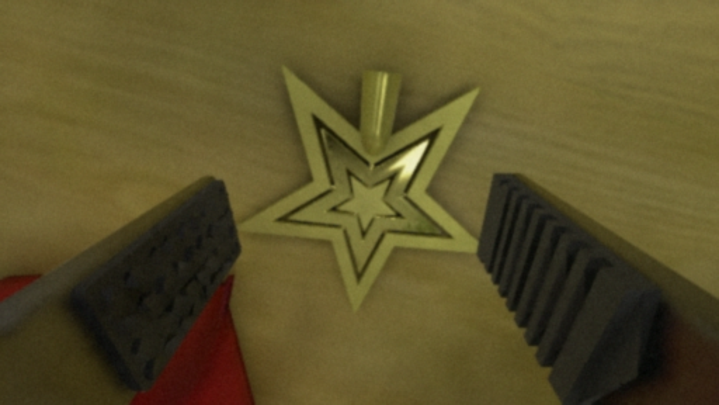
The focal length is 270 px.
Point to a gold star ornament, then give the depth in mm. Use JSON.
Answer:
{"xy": [378, 103], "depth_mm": 127}

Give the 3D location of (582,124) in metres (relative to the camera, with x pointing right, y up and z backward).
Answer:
(0.117, 0.041, -0.144)

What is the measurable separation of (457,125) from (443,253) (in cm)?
7.8

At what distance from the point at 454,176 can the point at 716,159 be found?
13.9 centimetres

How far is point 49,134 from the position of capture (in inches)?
6.07

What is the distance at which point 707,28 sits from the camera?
129 mm

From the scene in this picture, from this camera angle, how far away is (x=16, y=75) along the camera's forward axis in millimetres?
145

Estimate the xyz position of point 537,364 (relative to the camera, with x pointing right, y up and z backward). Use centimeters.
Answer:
(12.8, -11.6, -19.7)

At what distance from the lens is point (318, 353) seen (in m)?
0.200

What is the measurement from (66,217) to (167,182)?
73 mm

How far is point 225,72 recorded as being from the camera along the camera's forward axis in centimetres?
14.1

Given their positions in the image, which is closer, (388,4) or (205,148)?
(388,4)

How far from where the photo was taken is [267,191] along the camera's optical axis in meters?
0.161

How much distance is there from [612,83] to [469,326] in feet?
0.530

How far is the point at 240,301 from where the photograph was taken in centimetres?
18.7

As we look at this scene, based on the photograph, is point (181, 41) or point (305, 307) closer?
point (181, 41)

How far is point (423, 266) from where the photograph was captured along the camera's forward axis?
0.571ft

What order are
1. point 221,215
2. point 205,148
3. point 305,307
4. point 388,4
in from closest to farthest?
point 221,215, point 388,4, point 205,148, point 305,307
